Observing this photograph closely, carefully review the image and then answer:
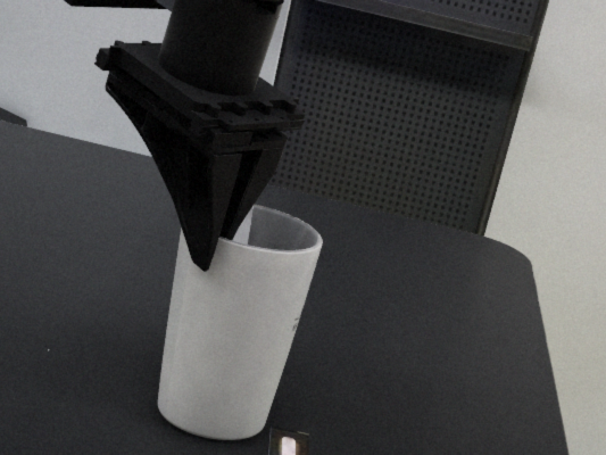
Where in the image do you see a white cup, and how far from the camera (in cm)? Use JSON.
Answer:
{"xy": [204, 374], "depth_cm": 74.1}

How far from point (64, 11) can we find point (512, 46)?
1.933ft

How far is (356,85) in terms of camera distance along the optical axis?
1.629 metres

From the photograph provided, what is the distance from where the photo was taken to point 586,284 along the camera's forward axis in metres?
1.662

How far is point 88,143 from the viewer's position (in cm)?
126.7

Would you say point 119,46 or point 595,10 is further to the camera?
point 595,10

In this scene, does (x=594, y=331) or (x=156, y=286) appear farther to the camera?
(x=594, y=331)

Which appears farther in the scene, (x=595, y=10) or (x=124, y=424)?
(x=595, y=10)

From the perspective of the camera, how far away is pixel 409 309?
3.371ft

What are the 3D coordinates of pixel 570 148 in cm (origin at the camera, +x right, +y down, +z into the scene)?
(34.5, -10.2, 161.1)

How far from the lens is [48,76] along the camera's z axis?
168.8cm

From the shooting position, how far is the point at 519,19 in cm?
157.2

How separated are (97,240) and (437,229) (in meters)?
0.375

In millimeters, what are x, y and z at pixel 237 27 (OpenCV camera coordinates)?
(-35, -106, 666)

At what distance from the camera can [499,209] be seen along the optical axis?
64.93 inches

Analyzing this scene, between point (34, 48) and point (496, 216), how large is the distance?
0.655 metres

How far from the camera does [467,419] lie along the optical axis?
0.860 m

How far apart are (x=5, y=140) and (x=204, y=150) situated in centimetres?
59.6
